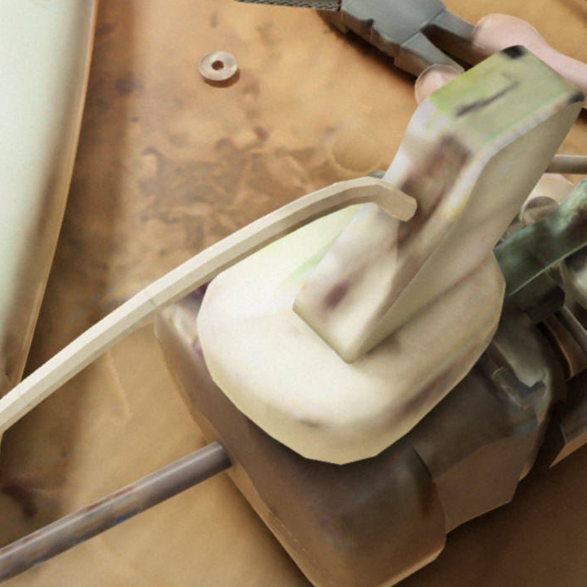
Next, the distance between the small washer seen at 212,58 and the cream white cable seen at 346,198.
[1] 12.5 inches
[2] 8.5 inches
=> 2
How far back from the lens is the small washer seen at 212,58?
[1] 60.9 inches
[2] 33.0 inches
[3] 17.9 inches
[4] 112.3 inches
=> 3
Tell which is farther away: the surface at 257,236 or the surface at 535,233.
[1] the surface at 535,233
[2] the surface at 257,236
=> 1
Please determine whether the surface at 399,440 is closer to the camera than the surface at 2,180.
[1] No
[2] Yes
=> 2
